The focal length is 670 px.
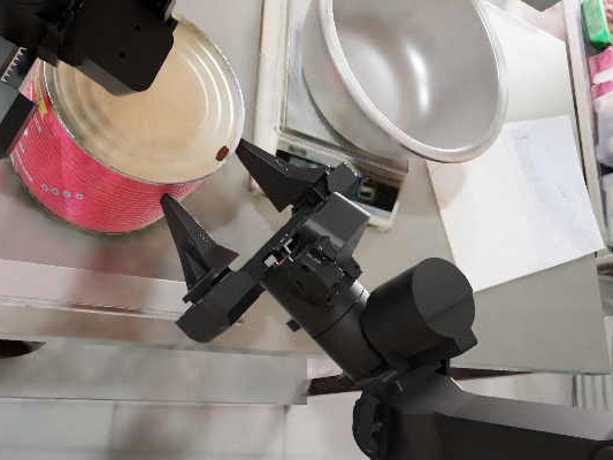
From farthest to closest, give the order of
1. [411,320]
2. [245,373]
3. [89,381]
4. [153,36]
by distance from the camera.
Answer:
[245,373] → [89,381] → [411,320] → [153,36]

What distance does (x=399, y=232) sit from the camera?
2.560 feet

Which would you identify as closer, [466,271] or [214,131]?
[214,131]

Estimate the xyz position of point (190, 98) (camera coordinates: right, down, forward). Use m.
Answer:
(-0.090, -0.102, 0.520)

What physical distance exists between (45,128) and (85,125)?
32mm

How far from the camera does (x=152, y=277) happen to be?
590 millimetres

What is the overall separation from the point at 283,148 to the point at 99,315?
0.233 metres

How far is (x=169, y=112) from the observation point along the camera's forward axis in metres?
0.505

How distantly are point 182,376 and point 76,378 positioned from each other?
0.678 ft

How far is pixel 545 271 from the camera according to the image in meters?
0.926

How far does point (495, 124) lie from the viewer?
66.9 centimetres

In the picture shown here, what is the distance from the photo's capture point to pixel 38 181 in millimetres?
517

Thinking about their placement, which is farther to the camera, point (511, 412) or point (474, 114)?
point (474, 114)

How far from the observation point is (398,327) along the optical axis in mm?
457

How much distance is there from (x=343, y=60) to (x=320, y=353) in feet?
0.946

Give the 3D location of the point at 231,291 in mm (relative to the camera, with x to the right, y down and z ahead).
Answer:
(-51, 42, 458)

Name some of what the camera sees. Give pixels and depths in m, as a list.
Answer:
- metal rail [119,289]: 0.558 m

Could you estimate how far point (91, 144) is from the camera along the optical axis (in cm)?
46.1
